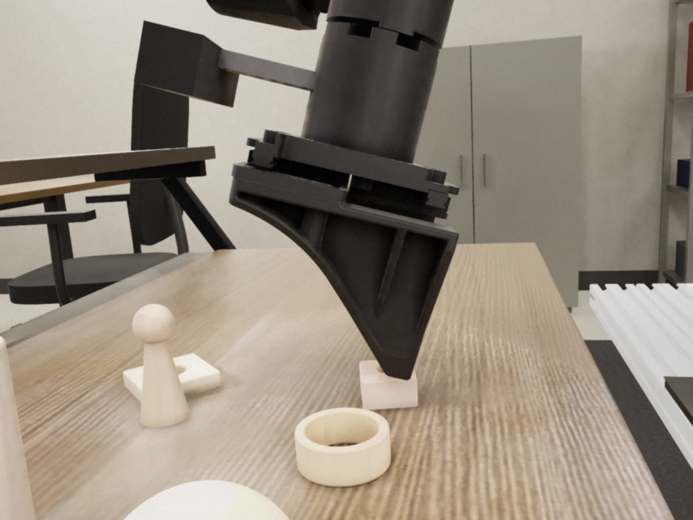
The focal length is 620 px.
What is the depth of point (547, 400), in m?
0.31
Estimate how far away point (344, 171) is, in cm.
27.2
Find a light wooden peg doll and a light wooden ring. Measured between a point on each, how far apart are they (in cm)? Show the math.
Light wooden peg doll: at (149, 328), depth ≈ 30.2 cm
Light wooden ring: at (357, 423), depth ≈ 27.9 cm
Gap in the image plane ≈ 10.9 cm
Depth gap = 30.2 - 27.9 = 2.3 cm
Straight-line distance = √(gap in the image plane² + depth gap²) = √(10.9² + 2.3²) = 11.1 cm
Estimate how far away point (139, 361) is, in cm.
40.8
